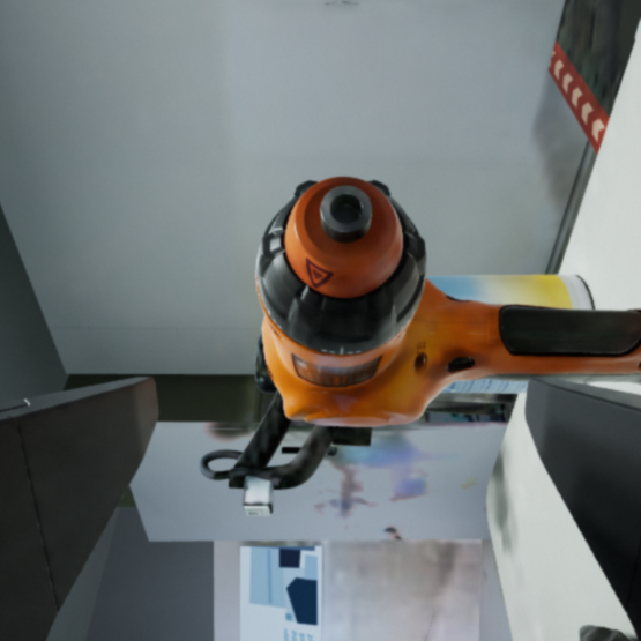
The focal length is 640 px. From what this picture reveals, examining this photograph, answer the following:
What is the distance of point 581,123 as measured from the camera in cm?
146.2

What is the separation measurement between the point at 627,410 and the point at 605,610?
0.489 meters

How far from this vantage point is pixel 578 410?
11.9 cm

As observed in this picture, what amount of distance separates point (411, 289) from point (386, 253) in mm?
23

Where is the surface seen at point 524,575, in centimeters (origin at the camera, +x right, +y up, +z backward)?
(22.7, -28.3, -70.0)

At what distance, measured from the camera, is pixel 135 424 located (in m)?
0.134

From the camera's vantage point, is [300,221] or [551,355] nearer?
[300,221]

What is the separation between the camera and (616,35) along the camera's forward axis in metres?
1.287

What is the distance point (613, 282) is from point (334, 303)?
0.401 meters

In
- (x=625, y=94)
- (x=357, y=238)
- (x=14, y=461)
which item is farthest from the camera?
(x=625, y=94)

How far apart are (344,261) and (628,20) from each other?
1358mm

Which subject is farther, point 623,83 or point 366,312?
point 623,83

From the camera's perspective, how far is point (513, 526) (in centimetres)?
74.3

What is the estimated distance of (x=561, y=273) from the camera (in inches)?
23.70

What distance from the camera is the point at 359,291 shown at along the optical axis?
0.162m

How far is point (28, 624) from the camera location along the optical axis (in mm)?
100

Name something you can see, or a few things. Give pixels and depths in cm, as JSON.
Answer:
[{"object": "orange drill", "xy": [367, 370], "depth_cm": 22.7}]

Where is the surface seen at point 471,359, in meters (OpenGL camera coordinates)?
(0.062, -0.016, -0.259)
